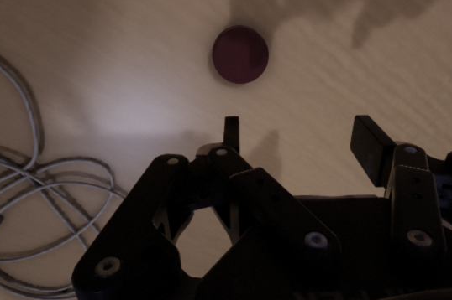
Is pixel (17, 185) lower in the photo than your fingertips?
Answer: yes
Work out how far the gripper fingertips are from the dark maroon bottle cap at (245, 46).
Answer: 74mm
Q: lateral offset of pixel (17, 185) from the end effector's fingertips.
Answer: 214mm to the left
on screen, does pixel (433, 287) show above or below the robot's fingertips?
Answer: below
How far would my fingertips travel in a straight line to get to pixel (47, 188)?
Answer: 216mm
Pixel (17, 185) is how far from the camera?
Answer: 247mm
